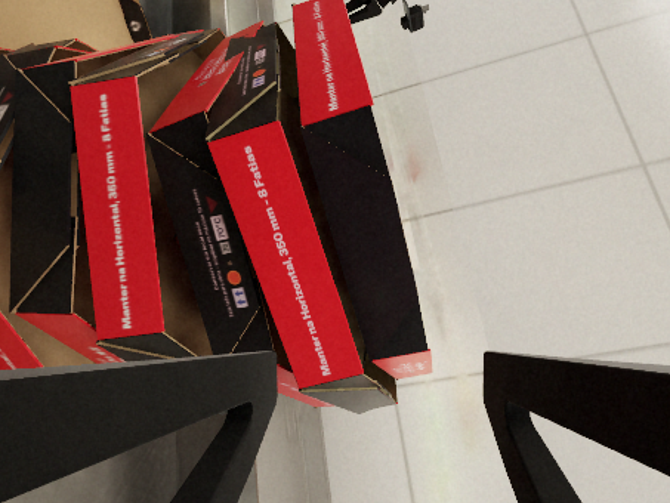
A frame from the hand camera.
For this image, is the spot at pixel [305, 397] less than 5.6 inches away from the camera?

no

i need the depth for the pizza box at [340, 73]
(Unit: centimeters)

approx. 16.3 centimeters

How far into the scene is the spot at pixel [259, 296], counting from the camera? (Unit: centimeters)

approx. 18.4 centimeters

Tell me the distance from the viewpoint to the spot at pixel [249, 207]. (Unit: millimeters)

approx. 164 millimeters

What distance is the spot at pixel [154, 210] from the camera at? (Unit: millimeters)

approx. 243 millimeters

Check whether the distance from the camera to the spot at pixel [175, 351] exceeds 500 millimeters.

no

